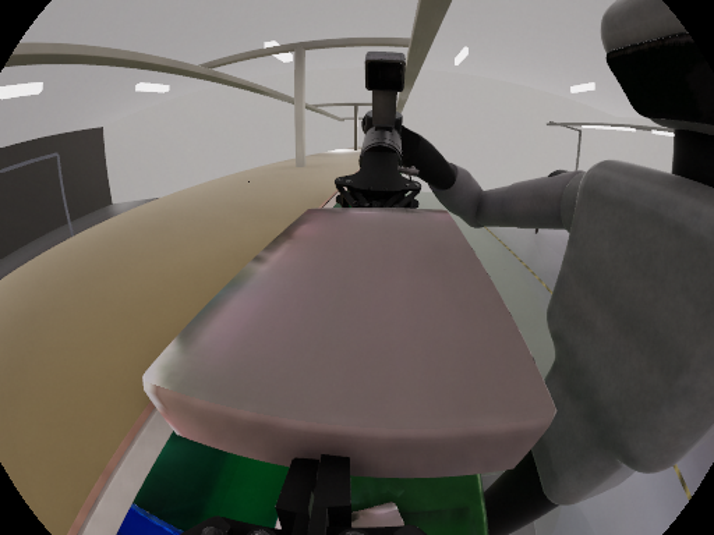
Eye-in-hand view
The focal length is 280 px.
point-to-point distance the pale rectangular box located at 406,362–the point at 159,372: 75 mm
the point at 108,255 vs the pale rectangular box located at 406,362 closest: the pale rectangular box located at 406,362
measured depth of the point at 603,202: 180 mm
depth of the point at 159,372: 67 mm
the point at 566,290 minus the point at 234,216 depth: -130 mm
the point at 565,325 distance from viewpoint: 237 mm
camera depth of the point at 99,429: 71 mm
